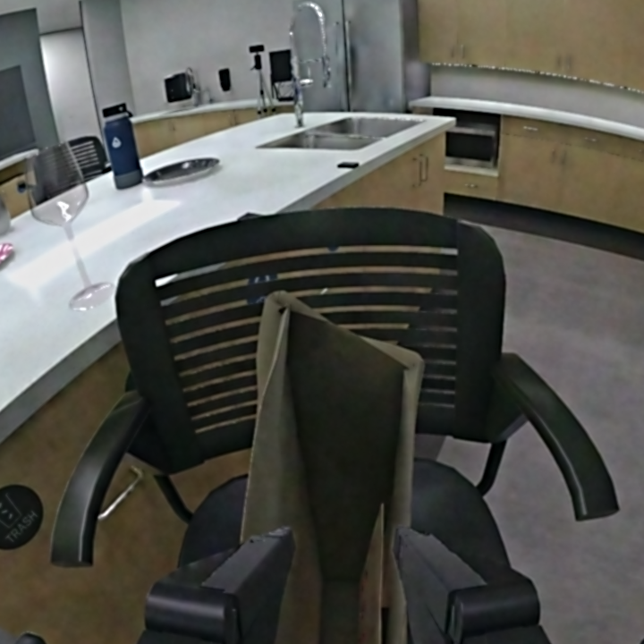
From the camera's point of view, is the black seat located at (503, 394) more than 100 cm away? Nope
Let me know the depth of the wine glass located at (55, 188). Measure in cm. Approx. 43.5 cm
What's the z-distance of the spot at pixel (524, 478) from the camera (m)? Approx. 1.227 m
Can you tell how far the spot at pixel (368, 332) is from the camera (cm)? Approx. 53.3 cm
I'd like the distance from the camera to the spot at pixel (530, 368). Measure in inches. Approx. 18.6 in
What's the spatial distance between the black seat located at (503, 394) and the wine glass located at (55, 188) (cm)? Approx. 61.5 cm
